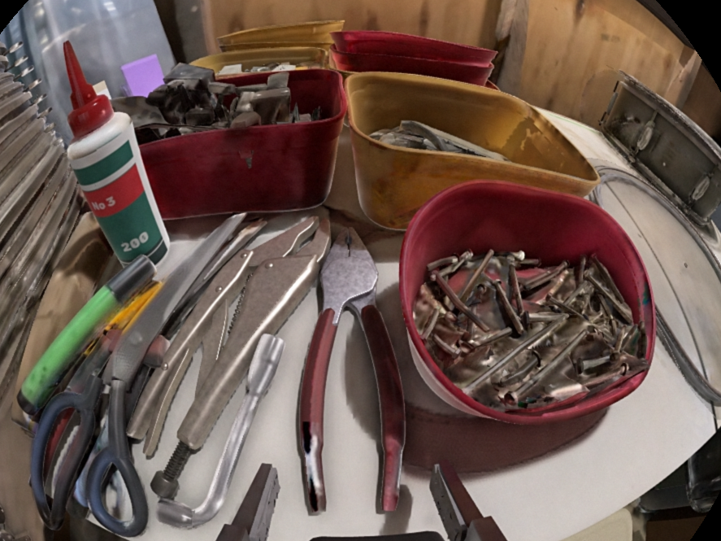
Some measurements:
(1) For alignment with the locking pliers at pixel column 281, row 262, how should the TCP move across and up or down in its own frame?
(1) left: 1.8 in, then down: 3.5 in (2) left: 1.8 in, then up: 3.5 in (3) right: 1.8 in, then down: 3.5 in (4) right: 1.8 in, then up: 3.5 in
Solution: 2
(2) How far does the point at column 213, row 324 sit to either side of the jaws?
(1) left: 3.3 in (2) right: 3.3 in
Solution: 1
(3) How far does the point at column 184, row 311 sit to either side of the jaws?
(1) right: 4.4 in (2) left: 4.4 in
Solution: 2
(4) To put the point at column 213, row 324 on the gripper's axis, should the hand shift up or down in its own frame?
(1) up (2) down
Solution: 1
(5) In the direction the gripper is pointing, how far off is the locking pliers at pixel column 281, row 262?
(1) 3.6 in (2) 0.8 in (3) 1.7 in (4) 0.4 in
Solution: 1
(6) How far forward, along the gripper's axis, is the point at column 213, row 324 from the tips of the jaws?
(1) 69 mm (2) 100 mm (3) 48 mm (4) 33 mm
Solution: 1
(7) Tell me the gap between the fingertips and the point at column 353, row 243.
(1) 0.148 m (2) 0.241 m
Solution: 1
